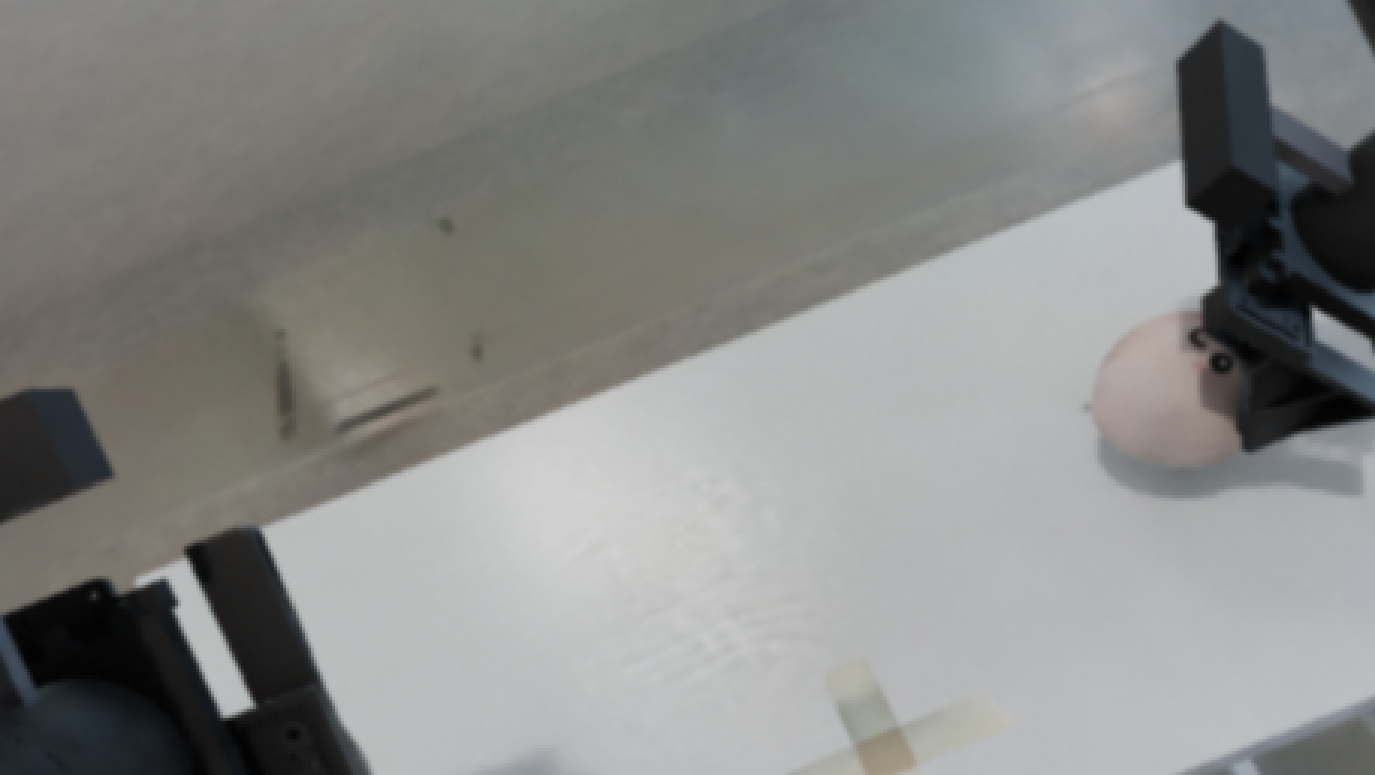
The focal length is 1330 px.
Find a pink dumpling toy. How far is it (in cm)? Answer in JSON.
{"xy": [1189, 417], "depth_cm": 65.2}
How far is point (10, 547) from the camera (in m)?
2.076
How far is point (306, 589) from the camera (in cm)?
83.7
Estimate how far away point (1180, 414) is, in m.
0.652
